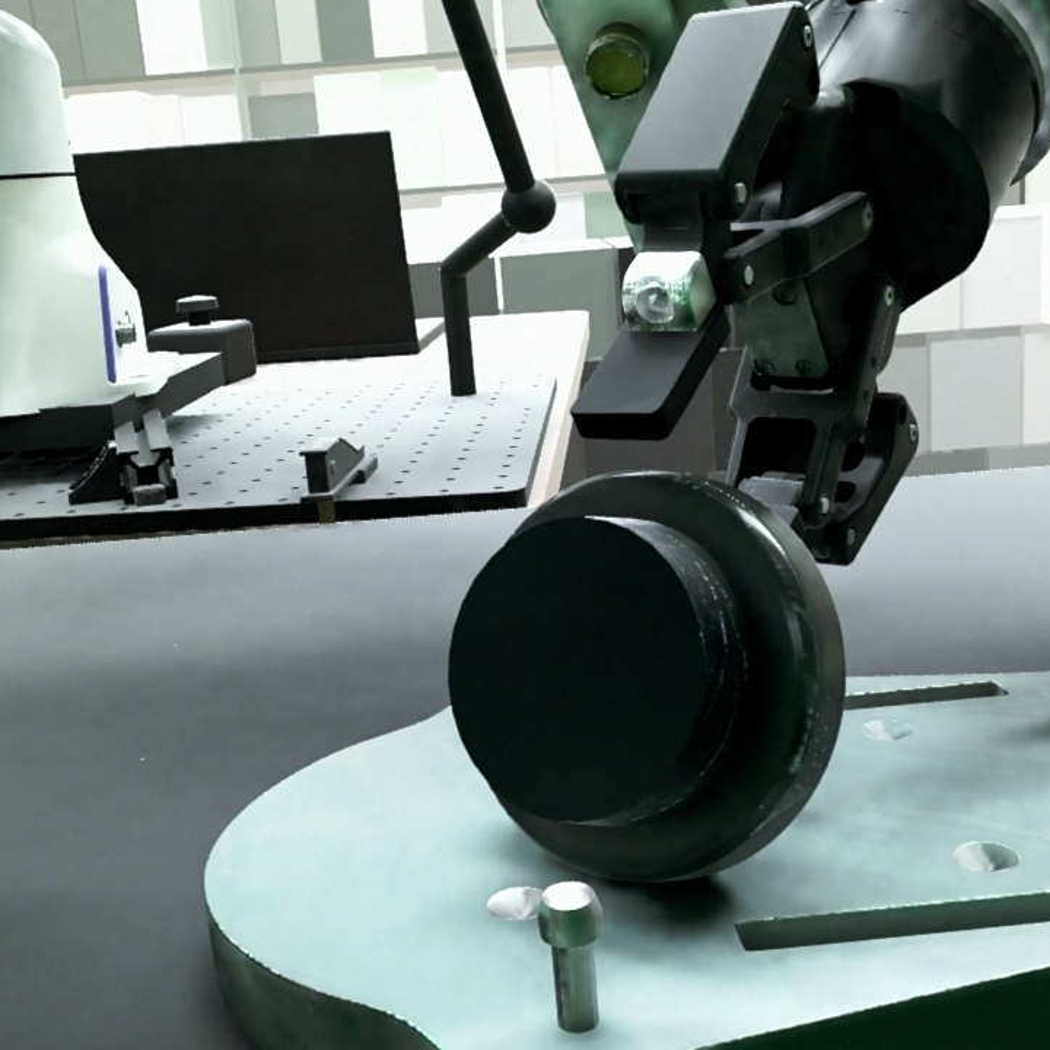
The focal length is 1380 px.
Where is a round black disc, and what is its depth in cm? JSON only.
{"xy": [655, 750], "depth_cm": 26.3}
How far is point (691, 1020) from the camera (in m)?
0.24
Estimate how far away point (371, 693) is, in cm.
47.6
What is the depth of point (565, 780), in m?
0.27
